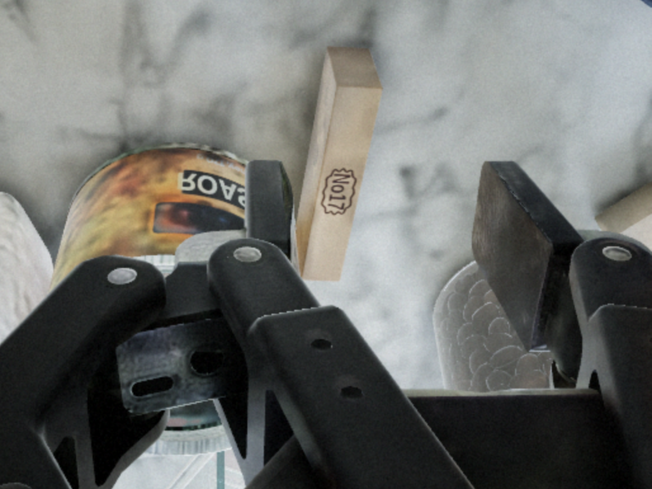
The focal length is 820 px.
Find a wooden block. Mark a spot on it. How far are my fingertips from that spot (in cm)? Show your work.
Where the fingertips would meet: pixel (378, 199), depth ~ 17.1 cm
Wooden block: pixel (346, 121), depth ~ 24.5 cm
Forward = object depth - fingertip depth = 24.5 - 17.1 = 7.4 cm
Right of the fingertips ~ 0.2 cm
Down from the fingertips ~ -2.2 cm
Total distance = sqrt(forward**2 + right**2 + down**2) = sqrt(7.4**2 + 0.2**2 + (-2.2)**2) = 7.7 cm
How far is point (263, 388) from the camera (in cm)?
10.0
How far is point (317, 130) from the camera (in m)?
0.265
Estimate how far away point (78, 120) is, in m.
0.273
